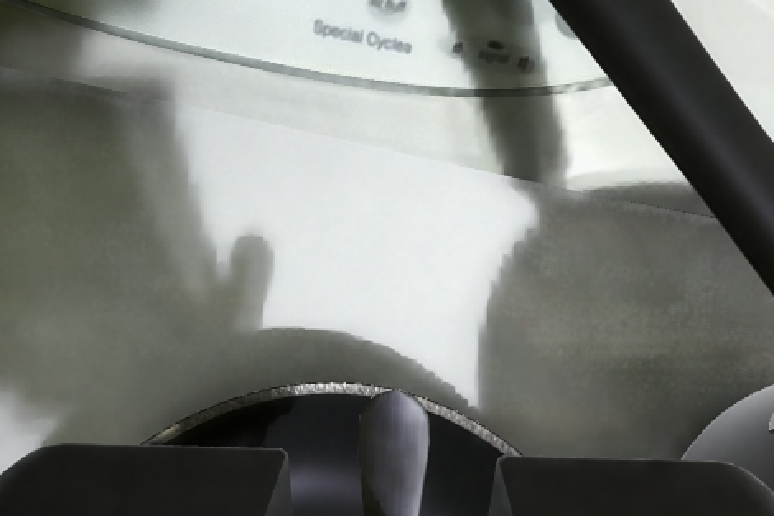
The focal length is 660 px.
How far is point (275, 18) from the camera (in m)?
0.270
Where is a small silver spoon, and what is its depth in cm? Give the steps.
Pixel: (394, 417)
Edge pixels: (361, 483), (424, 483)
Size in the image = 424 - 361 = 63 px
Physical size ≈ 1.4 cm
Depth = focal length · physical size / size in the image = 660 · 1.4 / 63 = 14.7 cm
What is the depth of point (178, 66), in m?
0.287
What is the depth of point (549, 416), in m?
0.259
